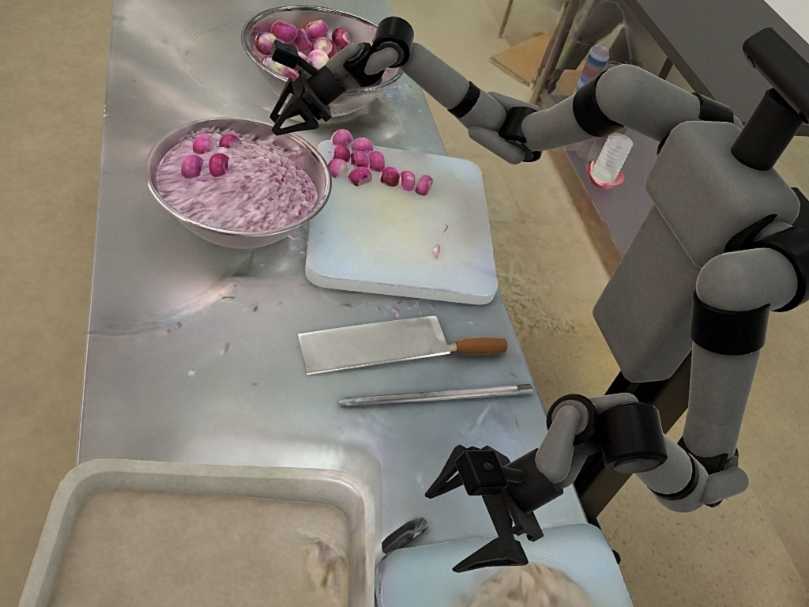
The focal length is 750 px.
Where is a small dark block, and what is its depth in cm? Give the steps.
Position in the image: (405, 532)
Opposite edges: (382, 549), (426, 520)
Size in the image = √((426 − 382)² + (549 − 520)²) = 53 px
Actual size ≈ 7.3 cm
Depth = focal length × actual size ÷ size in the image = 750 × 7.3 ÷ 53 = 103.3 cm
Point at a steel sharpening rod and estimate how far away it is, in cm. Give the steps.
Position in the image: (427, 394)
Opposite edges: (338, 402), (532, 388)
Size in the image = √((532 − 338)² + (402 − 388)²) = 195 px
Actual size ≈ 32.6 cm
Depth = focal length × actual size ÷ size in the image = 750 × 32.6 ÷ 195 = 125.4 cm
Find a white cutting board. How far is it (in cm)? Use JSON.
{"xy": [393, 240], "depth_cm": 140.0}
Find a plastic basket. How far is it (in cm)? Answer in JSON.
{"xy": [68, 501], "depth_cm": 83.9}
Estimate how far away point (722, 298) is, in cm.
88.3
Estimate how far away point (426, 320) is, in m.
1.301
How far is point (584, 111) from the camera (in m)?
1.138
